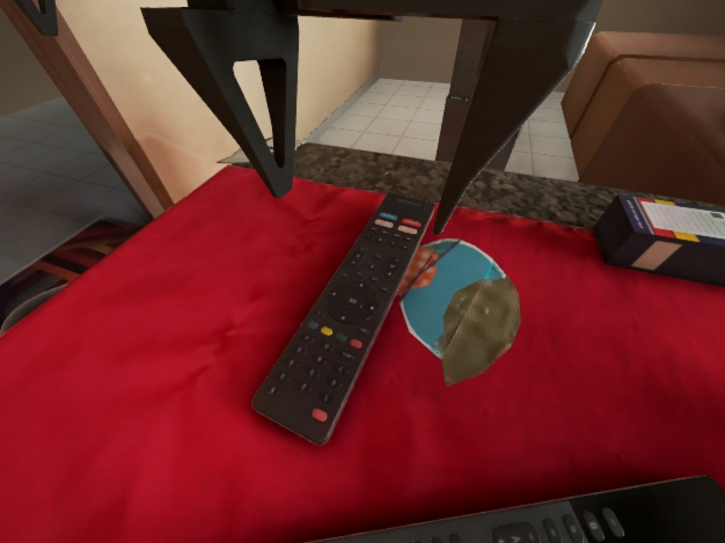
the spot at pixel (286, 493) vs the spot at pixel (420, 413) farther	The spot at pixel (420, 413)
depth to the long black remote at (290, 386)	16 cm
camera range to the spot at pixel (319, 188)	31 cm
the spot at pixel (61, 249) vs the spot at pixel (708, 386) closest	The spot at pixel (708, 386)
d(the spot at pixel (422, 372), the spot at pixel (158, 141))	128 cm
